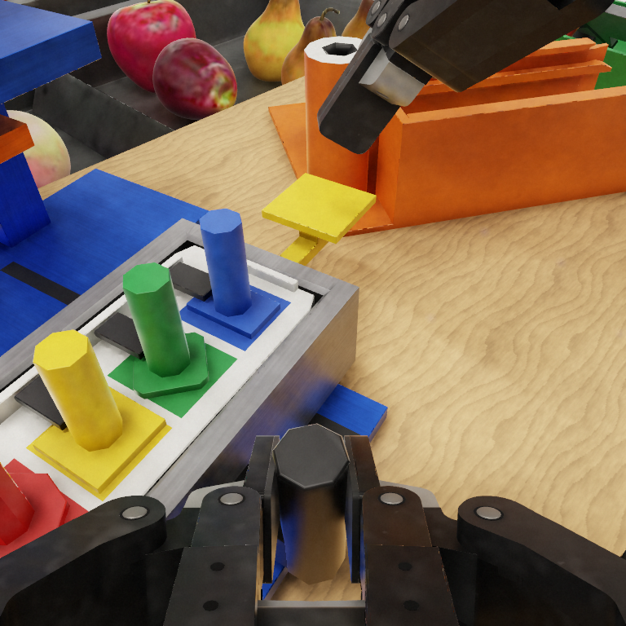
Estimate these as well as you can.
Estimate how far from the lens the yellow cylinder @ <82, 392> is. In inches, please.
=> 5.9 inches from the camera.
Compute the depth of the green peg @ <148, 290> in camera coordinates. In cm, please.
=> I'd estimate 16.2 centimeters.
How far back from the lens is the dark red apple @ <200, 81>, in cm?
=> Depth: 55.9 centimeters.
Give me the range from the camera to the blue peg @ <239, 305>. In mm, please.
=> Roughly 202 millimeters from the viewpoint.
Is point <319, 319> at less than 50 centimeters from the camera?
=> Yes.
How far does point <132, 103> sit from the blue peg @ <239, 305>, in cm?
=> Around 53.2 centimeters.
